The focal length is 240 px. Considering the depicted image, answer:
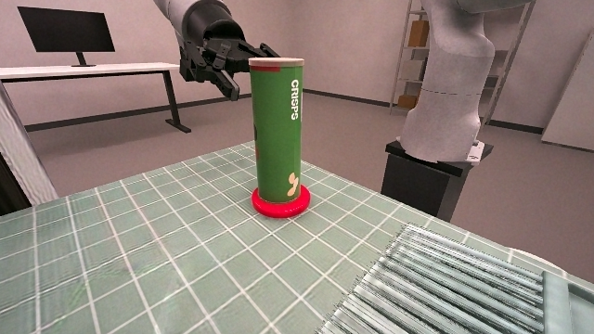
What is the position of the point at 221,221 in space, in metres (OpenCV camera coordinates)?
(-0.111, 0.080, 0.353)

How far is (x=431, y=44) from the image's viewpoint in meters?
0.483

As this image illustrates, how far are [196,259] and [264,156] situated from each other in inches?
6.07

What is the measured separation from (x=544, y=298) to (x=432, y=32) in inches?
20.57

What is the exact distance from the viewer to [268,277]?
268mm

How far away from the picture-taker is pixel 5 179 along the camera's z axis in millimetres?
430

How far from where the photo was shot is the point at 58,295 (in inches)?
9.71

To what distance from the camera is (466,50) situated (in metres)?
0.430

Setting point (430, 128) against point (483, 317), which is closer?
point (483, 317)

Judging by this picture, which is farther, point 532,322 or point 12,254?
point 12,254

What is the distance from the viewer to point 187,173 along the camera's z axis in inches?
18.93

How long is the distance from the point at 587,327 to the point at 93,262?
0.405m

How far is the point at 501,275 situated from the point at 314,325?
0.555ft

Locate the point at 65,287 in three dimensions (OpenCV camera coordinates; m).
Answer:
(-0.246, 0.128, 0.255)

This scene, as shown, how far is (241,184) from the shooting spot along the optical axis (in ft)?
1.469

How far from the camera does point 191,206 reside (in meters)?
0.385

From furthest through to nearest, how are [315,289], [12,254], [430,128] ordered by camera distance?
1. [430,128]
2. [12,254]
3. [315,289]
